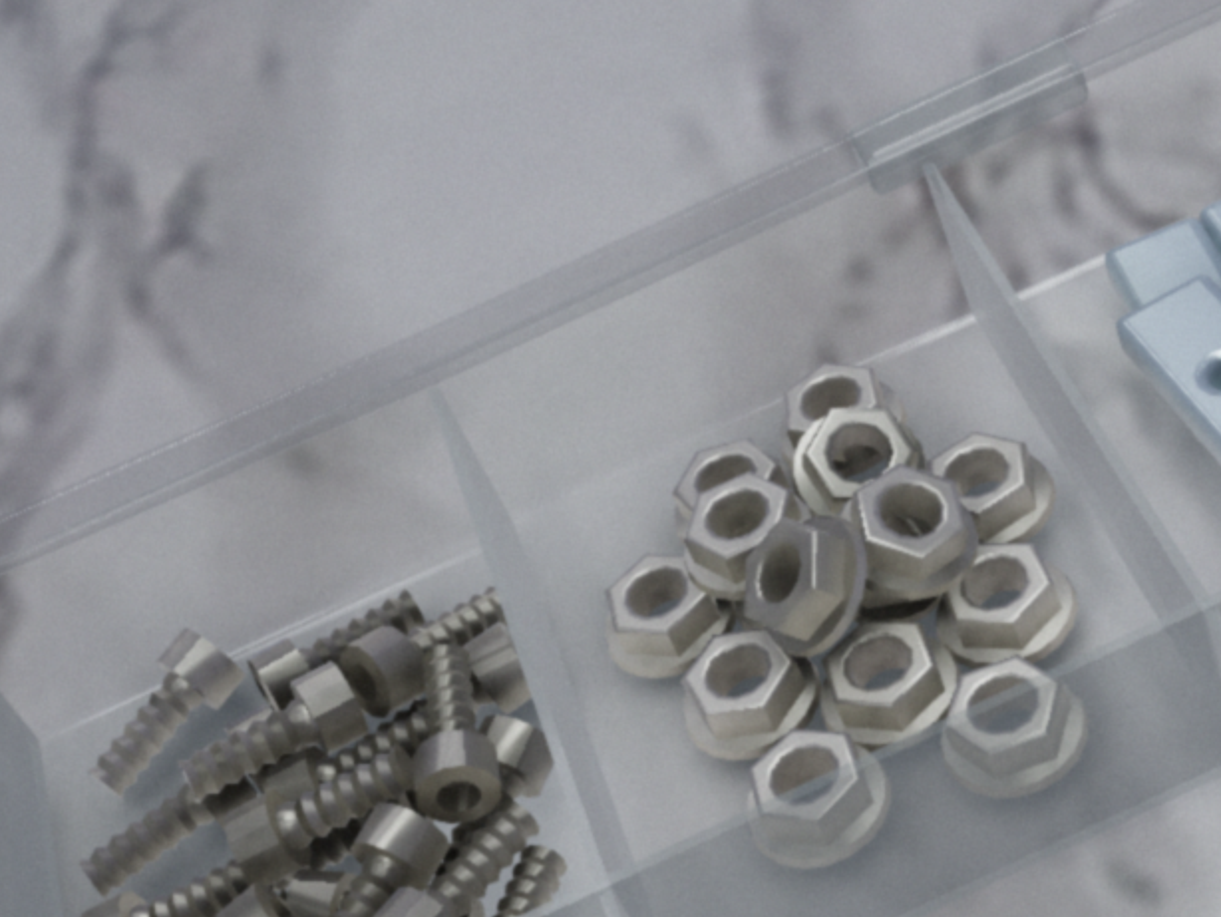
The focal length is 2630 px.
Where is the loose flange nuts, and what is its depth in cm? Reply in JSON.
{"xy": [909, 555], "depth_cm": 21.9}
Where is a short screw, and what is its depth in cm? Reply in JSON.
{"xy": [211, 679], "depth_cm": 24.1}
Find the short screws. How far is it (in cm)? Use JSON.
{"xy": [444, 780], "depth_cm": 21.6}
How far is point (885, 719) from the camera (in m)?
0.218
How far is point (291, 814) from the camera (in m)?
0.219
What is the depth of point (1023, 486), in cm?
22.9
